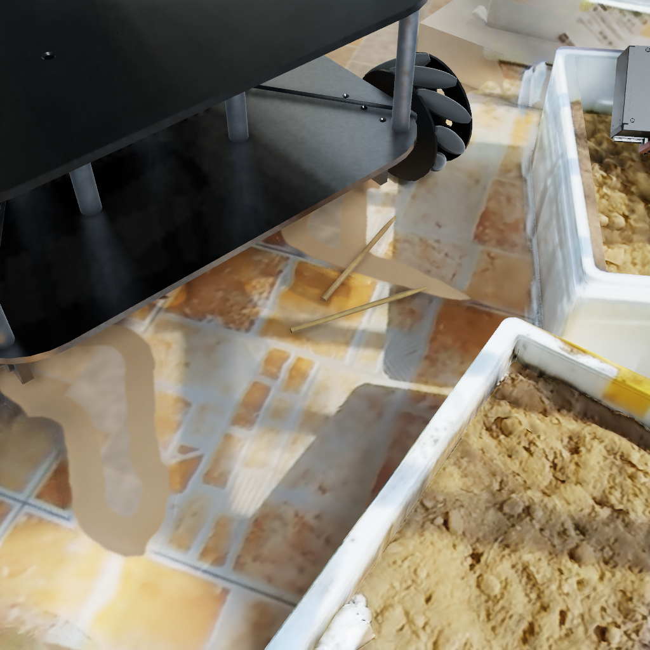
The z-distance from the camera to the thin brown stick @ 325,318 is 92.0 cm.
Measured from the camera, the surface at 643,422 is 71.9 cm away.
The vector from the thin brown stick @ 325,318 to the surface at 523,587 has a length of 39.0 cm.
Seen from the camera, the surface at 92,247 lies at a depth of 80.6 cm.
